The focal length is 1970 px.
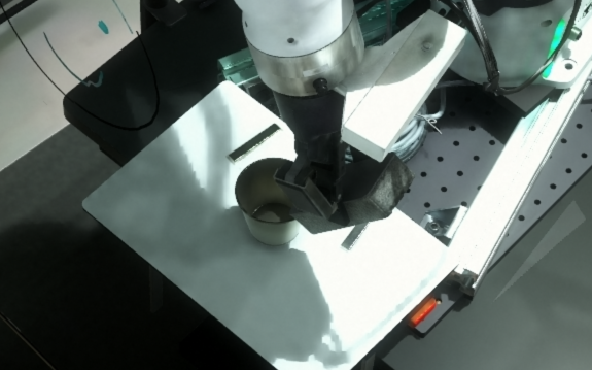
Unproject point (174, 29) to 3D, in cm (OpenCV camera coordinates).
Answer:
(-12.5, -16.0, 202.3)

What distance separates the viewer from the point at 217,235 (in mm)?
1821

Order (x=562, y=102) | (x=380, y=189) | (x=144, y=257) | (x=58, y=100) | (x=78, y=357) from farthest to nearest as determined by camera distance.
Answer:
(x=58, y=100) → (x=78, y=357) → (x=562, y=102) → (x=144, y=257) → (x=380, y=189)

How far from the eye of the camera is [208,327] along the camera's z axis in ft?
8.490

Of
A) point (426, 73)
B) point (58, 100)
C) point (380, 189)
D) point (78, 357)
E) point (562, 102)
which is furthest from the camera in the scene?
point (58, 100)

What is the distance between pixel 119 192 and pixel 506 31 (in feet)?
1.302

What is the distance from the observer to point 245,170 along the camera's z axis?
1787mm

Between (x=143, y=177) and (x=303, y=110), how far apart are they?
0.336 metres

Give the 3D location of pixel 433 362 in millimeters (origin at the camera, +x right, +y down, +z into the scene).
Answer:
(127, 163, 1817)

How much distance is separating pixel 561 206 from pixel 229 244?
340 mm

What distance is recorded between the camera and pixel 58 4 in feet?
9.890

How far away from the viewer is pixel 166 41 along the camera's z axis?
6.607 feet

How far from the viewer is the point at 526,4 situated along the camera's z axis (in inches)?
72.53

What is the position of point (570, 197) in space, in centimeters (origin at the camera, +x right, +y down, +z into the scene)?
(26.9, 1.2, 192.8)

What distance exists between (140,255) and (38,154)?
1.073 m

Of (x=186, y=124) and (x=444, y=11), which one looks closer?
(x=444, y=11)

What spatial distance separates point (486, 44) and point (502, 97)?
15.04 inches

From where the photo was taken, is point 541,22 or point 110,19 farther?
point 110,19

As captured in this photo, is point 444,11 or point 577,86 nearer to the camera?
point 444,11

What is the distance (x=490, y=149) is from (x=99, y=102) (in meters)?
0.392

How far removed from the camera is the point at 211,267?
1802 millimetres

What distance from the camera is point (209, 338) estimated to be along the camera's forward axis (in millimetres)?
2578

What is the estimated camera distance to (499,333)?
183.7 centimetres
